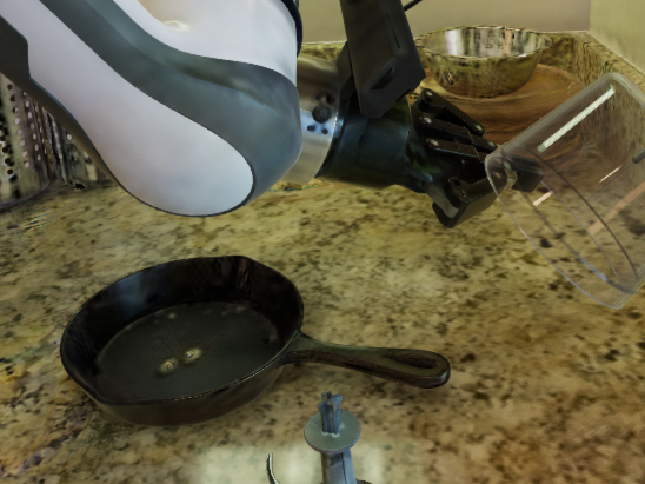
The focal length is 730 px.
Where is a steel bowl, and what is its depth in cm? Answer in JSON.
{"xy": [504, 53], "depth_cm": 80.8}
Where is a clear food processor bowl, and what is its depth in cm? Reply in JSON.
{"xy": [611, 213], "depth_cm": 43.8}
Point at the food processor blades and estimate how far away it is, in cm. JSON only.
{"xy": [337, 433], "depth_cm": 35.2}
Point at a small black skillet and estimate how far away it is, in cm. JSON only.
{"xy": [210, 359], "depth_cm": 49.0}
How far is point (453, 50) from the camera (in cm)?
81.3
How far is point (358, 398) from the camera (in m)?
0.46
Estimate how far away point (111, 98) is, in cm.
30.2
